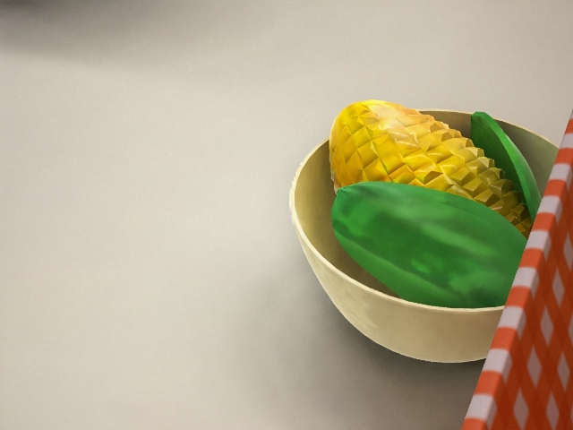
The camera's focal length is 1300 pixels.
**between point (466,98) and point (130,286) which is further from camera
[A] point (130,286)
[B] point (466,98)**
[B] point (466,98)

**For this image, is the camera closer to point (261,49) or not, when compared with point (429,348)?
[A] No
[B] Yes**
[A] No

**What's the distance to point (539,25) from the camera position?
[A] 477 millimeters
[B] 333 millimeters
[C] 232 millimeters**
[A] 477 millimeters

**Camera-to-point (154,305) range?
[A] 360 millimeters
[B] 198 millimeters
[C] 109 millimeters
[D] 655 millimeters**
[A] 360 millimeters

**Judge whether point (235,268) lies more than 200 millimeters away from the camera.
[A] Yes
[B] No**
[A] Yes

